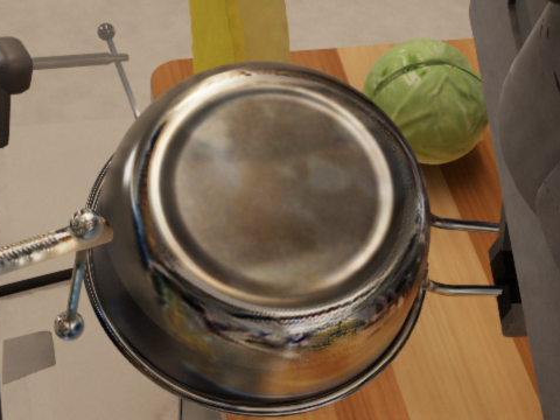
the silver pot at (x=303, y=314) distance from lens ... 45.7 centimeters
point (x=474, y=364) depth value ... 62.9 centimeters
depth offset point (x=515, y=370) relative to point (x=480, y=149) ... -10.7 centimeters
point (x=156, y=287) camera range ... 46.0 centimeters
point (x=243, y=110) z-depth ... 48.6 centimeters
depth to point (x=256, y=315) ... 45.5 centimeters
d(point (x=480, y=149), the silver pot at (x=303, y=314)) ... 30.1 centimeters
